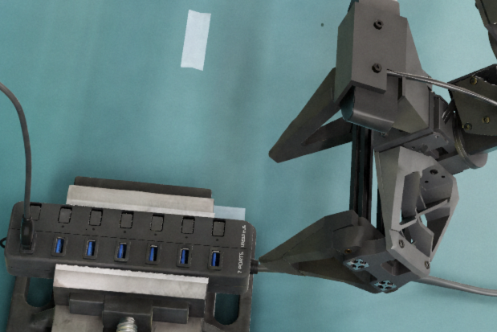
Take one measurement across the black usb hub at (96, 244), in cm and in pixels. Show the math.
Real size: about 16.5 cm
Edges: (4, 237), (250, 258)
Size in pixels = sqrt((250 - 4)^2 + (258 - 237)^2) = 247 px
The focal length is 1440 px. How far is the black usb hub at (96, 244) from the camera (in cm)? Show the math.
Distance from the camera = focal length * real size / size in pixels = 1440 * 16.5 / 247 = 96.2 cm
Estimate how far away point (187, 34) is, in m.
1.144
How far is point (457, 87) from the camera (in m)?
0.804
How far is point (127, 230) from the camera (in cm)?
97.0
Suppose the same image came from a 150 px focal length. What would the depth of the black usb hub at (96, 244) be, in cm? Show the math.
Distance from the camera = focal length * real size / size in pixels = 150 * 16.5 / 247 = 10.0 cm
